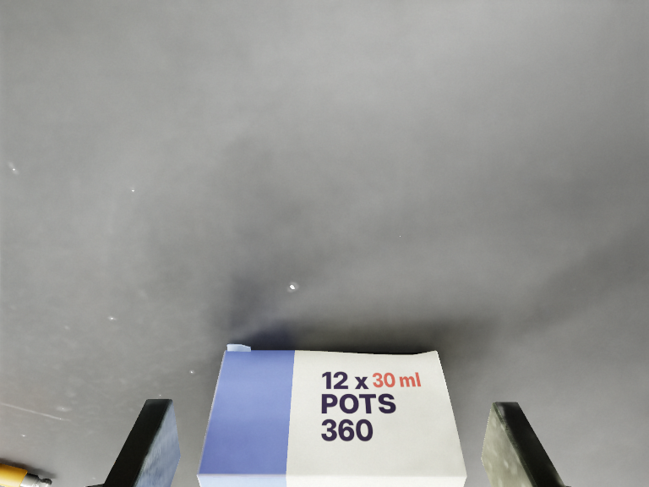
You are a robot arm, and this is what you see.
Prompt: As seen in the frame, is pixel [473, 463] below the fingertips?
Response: yes

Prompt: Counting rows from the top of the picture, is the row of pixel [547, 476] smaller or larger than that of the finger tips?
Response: larger

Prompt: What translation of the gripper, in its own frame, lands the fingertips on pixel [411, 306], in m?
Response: 0.025 m right, 0.023 m up, 0.013 m forward

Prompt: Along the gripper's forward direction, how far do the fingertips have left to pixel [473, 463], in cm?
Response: ~3.3 cm

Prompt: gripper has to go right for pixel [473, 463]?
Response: yes

